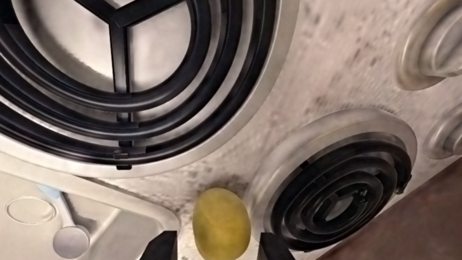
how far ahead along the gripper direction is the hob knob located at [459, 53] 0.6 inches
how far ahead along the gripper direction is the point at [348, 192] 1.4 inches
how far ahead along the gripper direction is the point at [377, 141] 0.8 inches
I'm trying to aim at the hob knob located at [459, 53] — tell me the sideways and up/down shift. Right by 4.6 inches, up by 4.0 inches
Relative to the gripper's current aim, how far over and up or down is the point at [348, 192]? Right by 3.8 inches, up by 0.3 inches
